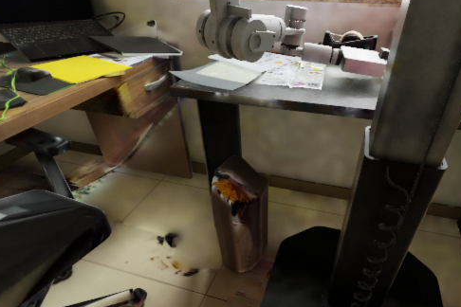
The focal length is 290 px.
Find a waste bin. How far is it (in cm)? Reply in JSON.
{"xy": [238, 178], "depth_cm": 109.1}
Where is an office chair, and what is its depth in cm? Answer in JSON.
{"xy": [6, 258], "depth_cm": 67.8}
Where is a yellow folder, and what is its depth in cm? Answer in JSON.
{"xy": [81, 71], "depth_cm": 105.1}
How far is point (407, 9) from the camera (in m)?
0.41
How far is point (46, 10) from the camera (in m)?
1.34
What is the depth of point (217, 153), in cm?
130.7
